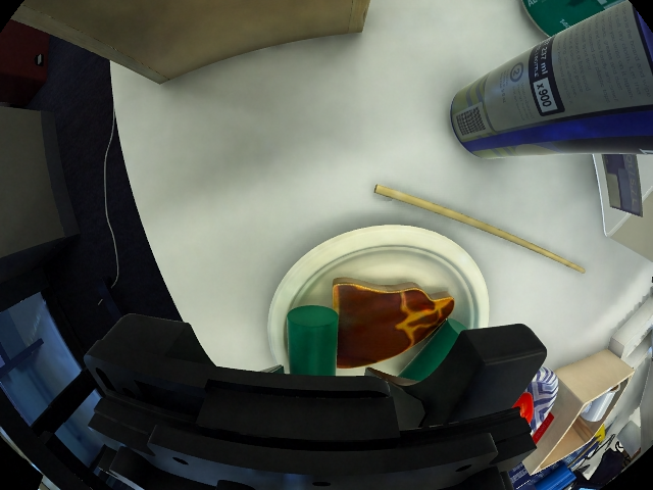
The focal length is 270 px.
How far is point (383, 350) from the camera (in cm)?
16.6
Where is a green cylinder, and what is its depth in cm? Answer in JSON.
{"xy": [305, 343], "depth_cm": 13.6}
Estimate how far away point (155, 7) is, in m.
0.064
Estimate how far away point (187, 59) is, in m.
0.118
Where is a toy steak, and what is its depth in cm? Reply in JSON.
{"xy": [375, 338], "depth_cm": 16.3}
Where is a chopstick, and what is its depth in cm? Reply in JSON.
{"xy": [486, 228], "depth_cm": 15.5}
